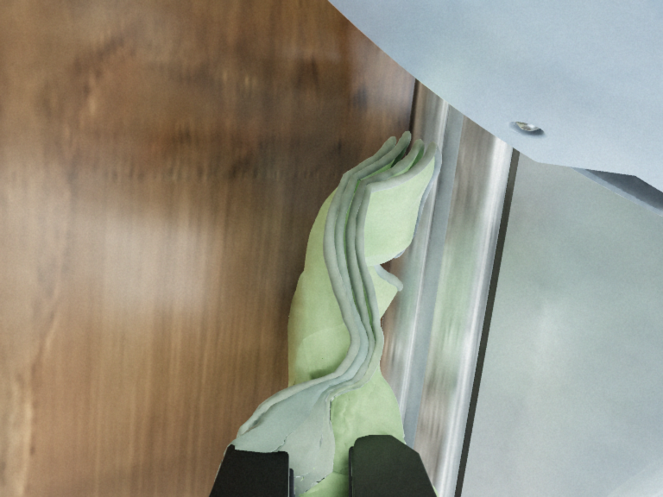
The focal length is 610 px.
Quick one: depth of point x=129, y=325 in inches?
6.3 inches.
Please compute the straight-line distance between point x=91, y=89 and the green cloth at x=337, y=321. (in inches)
3.1 inches.
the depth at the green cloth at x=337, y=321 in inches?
4.7 inches.
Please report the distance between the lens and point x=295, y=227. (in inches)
7.6 inches.
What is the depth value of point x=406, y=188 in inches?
5.8 inches.
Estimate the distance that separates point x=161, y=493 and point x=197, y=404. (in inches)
1.1 inches.
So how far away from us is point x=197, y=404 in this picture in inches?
7.1 inches.
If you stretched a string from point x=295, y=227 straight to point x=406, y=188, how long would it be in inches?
2.1 inches.
